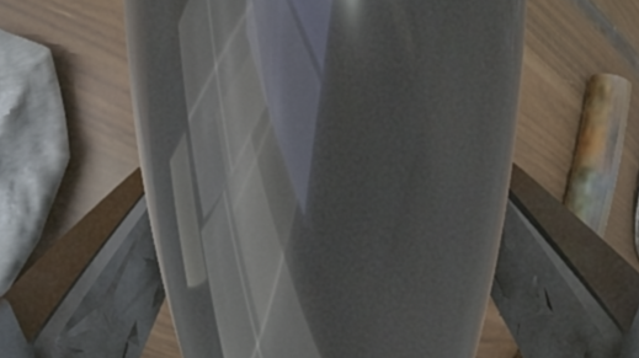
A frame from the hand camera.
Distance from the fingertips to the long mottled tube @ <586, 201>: 29.0cm.
